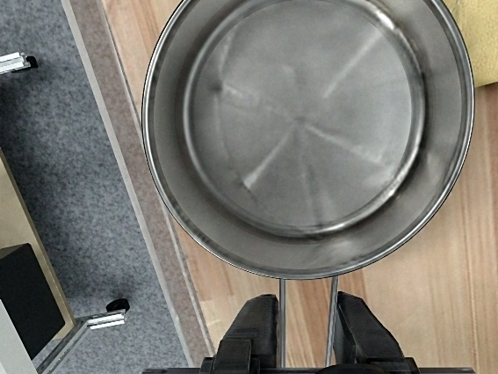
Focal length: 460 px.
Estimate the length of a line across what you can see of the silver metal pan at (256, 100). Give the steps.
Physical size: about 9.7 cm
Edges: (149, 170), (461, 170)
Apparent size = 461 - 149 = 312 px
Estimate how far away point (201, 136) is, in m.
0.165
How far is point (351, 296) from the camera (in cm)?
16.9
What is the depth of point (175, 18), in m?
0.128
